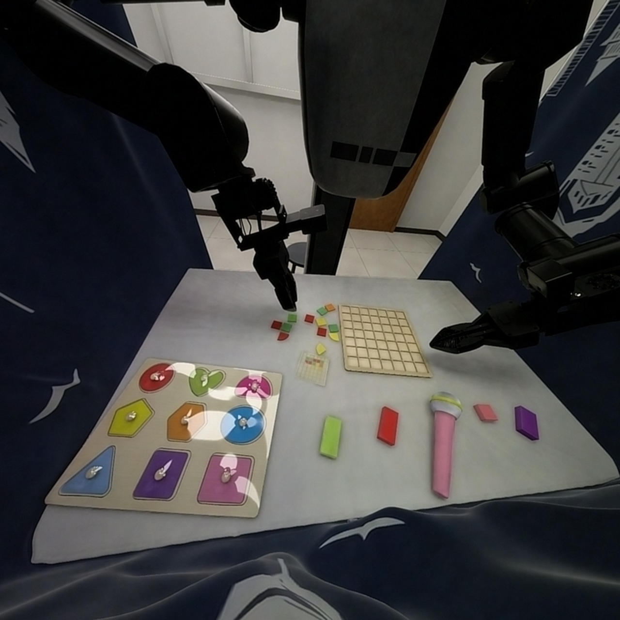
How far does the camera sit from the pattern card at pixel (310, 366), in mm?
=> 433 millimeters.
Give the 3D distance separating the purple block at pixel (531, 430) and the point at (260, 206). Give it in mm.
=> 681 millimeters.
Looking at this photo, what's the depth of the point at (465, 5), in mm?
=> 253 millimeters.
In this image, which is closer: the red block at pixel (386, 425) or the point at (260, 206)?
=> The point at (260, 206).
